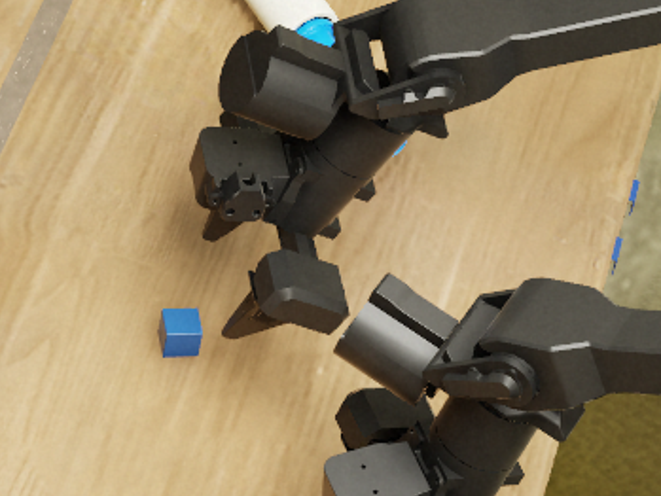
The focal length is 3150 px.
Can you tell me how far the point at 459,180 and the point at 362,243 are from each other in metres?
0.105

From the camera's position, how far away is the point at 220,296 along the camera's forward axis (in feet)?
7.399

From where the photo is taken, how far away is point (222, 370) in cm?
221.0

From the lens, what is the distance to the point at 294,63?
6.630ft

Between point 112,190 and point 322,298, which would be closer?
point 322,298

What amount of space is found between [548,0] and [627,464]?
1.212 m

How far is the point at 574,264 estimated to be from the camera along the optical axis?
2.332 metres

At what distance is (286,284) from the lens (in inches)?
81.31

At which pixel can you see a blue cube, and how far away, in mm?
(184, 332), 2193 mm

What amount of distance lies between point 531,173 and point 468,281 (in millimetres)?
127

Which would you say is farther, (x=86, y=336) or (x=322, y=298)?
(x=86, y=336)

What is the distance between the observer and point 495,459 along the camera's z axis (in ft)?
6.285

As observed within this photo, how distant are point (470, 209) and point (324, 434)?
0.254 meters

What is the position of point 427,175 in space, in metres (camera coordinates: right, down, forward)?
(0.073, -0.055, 2.368)

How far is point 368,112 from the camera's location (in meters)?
2.025

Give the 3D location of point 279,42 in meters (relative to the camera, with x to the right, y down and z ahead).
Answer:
(-0.033, -0.131, 2.009)

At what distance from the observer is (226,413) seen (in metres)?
2.184

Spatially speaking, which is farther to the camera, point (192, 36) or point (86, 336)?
point (192, 36)
